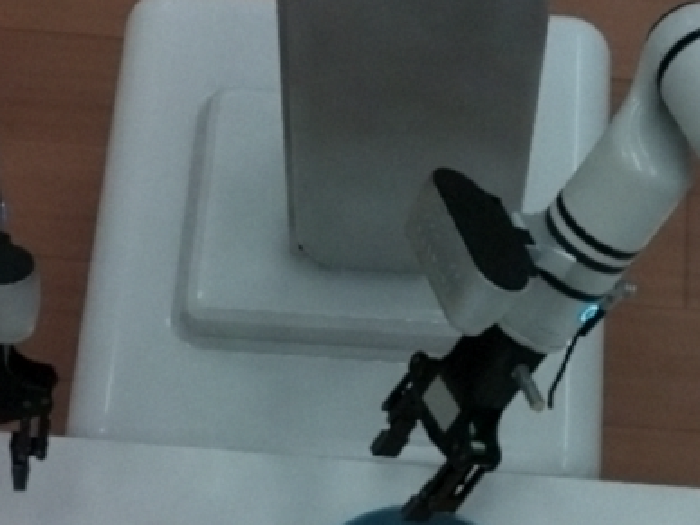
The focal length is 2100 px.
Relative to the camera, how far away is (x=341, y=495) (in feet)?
4.63

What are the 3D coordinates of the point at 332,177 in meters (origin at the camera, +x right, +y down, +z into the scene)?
(-0.014, -0.073, 1.811)

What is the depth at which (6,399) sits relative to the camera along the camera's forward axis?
1.19m

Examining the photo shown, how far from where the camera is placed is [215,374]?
1946mm

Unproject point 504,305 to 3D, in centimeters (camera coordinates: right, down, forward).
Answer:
(8.2, 2.3, 111.6)

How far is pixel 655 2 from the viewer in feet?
8.29

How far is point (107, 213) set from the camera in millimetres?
2046

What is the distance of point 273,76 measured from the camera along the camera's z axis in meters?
2.11

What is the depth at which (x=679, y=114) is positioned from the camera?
111.5 cm

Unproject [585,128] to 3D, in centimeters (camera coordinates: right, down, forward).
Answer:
(23.4, -13.3, 208.5)

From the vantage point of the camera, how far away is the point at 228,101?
204.8 centimetres

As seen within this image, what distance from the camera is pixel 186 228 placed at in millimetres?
2017
